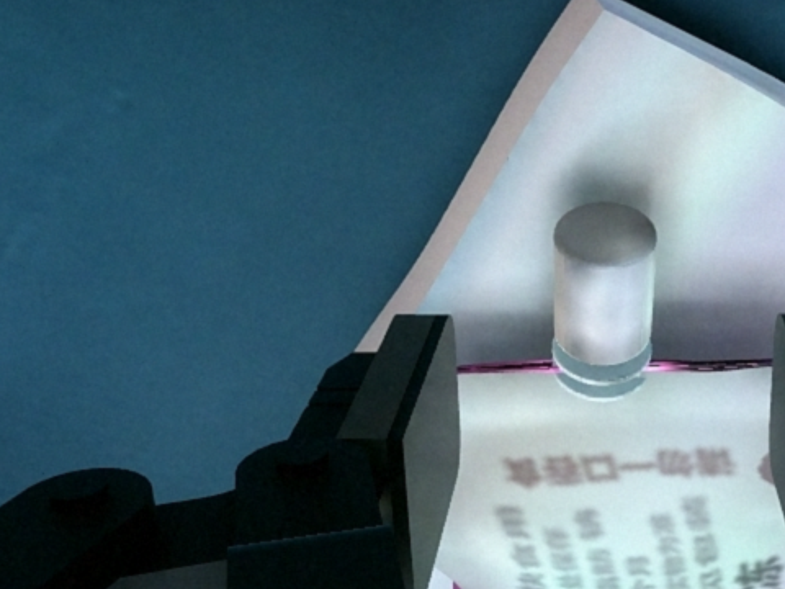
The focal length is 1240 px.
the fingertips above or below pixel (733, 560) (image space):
Above.
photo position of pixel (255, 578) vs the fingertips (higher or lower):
Lower.
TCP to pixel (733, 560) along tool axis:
62 mm.
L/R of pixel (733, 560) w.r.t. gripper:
Right.
